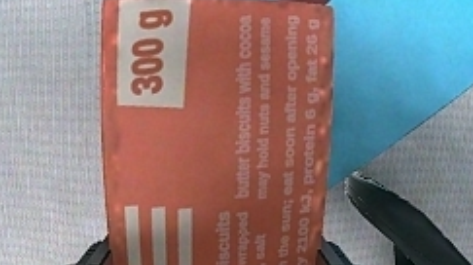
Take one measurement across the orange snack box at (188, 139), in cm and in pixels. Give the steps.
Physical span ≈ 8.2 cm
Opposite edges: (101, 137), (330, 144)
Span in pixels = √((330 - 101)² + (144 - 137)²) = 229 px
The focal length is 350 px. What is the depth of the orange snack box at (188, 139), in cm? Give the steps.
Depth = focal length × physical span / span in pixels = 350 × 8.2 / 229 = 12.5 cm
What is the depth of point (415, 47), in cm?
17.7
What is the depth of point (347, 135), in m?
0.20
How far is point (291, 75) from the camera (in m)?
0.12
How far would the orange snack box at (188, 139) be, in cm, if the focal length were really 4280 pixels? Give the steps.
Depth = focal length × physical span / span in pixels = 4280 × 8.2 / 229 = 153.3 cm
